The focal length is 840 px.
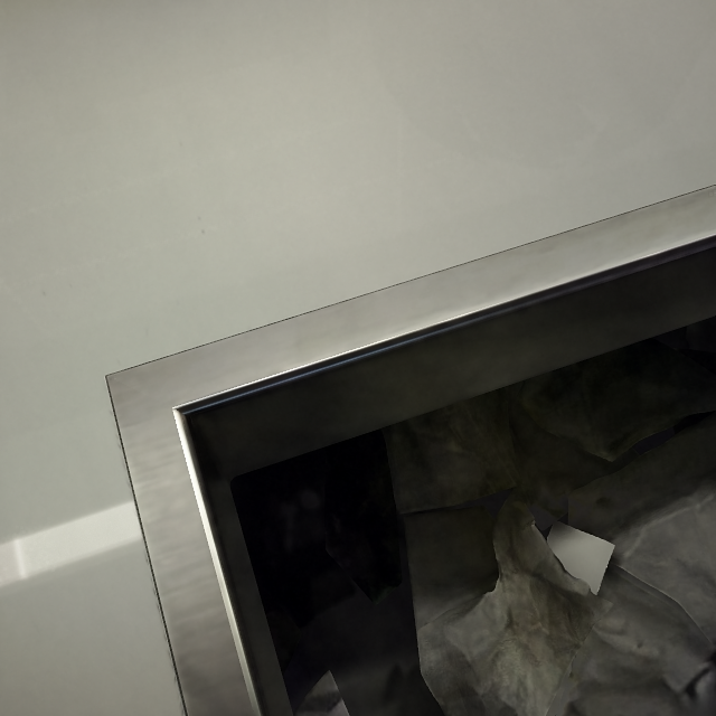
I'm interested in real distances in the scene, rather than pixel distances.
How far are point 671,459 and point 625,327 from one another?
16.5 centimetres

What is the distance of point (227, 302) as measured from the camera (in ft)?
0.817

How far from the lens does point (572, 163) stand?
0.266m

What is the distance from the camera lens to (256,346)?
242 mm

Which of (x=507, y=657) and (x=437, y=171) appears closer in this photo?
(x=437, y=171)

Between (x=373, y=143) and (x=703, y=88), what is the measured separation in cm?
11.0

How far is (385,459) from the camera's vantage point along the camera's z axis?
1.501 ft

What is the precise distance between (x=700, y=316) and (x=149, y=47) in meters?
0.224

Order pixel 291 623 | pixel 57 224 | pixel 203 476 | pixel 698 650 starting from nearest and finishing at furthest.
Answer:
pixel 203 476 → pixel 57 224 → pixel 698 650 → pixel 291 623

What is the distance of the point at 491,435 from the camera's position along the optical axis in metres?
0.454

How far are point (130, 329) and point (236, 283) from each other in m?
0.034

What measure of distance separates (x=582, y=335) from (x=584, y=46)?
9.8cm

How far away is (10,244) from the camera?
25.7cm

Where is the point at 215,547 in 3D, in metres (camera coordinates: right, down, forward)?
(-0.037, 0.050, 0.221)

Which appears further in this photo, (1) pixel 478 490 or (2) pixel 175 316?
(1) pixel 478 490

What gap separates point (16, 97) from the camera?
0.278m

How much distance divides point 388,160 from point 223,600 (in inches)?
5.59

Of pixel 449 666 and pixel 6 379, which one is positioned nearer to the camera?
pixel 6 379

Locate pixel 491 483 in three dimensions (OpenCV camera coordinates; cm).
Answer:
(7.1, 6.7, 45.0)

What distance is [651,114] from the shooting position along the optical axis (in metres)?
0.273

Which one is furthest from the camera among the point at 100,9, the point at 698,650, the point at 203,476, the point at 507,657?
the point at 698,650

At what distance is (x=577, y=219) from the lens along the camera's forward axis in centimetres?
25.8

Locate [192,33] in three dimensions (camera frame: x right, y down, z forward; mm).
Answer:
(-56, -111, 287)
